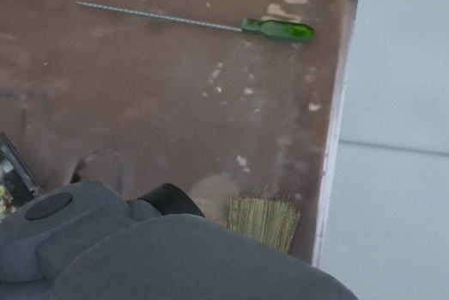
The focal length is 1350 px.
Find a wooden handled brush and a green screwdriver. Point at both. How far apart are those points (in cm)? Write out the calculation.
Wooden handled brush: at (272, 215), depth ≈ 97.9 cm
Green screwdriver: at (306, 34), depth ≈ 102.9 cm
Difference in the image plane ≈ 13.5 cm
Depth difference = 102.9 - 97.9 = 5.0 cm
Straight-line distance = sqrt(difference in the image plane^2 + depth difference^2) = sqrt(13.5^2 + 5.0^2) = 14.4 cm
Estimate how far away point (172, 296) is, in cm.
45.5
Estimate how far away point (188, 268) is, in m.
0.471
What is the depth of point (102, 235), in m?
0.545
